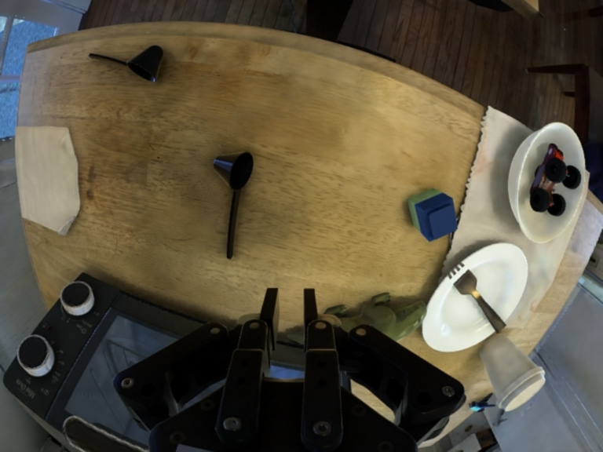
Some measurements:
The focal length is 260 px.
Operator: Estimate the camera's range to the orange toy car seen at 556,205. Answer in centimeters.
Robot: 20.4
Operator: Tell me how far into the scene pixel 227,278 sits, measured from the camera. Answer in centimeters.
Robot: 27.4
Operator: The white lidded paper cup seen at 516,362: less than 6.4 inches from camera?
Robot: Nope
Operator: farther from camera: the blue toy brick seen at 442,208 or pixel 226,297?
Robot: pixel 226,297
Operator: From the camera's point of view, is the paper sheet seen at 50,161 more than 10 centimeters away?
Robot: Yep
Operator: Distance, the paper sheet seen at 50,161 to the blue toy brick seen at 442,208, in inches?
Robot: 17.6
